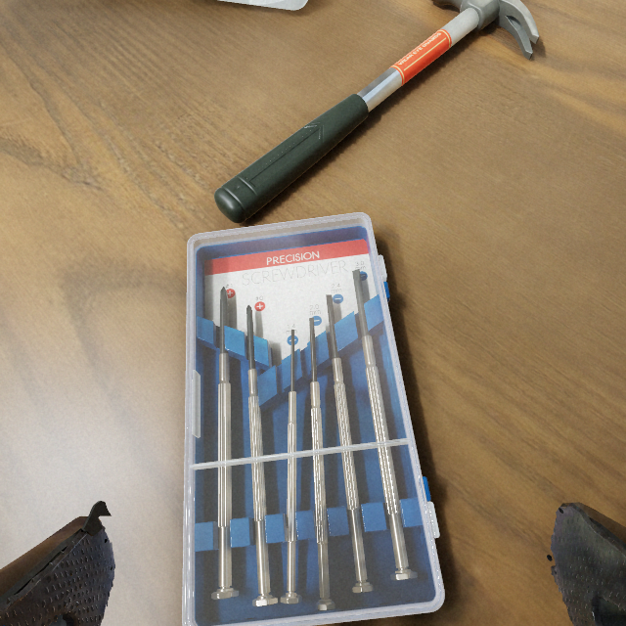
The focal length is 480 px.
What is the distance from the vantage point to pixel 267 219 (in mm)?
205

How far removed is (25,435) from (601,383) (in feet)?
0.662

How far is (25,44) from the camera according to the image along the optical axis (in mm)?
273

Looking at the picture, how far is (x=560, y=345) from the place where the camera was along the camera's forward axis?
170 millimetres

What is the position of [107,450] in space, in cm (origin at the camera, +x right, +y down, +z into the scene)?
(-7.2, 4.8, 16.7)

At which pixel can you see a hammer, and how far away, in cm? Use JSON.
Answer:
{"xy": [275, 173], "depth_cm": 19.9}

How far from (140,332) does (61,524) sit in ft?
0.230

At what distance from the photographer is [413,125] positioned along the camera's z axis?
0.728ft

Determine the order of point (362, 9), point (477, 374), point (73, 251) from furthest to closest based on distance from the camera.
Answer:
1. point (362, 9)
2. point (73, 251)
3. point (477, 374)

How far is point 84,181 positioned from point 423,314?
0.166 m

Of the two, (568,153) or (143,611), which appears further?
(568,153)

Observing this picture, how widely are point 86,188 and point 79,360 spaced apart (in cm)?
8.6

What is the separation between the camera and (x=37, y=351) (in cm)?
18.6

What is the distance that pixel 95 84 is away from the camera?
25.3 cm

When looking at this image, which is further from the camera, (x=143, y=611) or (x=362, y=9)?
(x=362, y=9)

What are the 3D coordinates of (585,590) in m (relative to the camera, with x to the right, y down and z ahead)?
(0.044, 0.045, 0.078)

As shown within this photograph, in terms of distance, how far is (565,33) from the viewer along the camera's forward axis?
0.241m

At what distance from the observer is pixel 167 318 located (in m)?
0.188
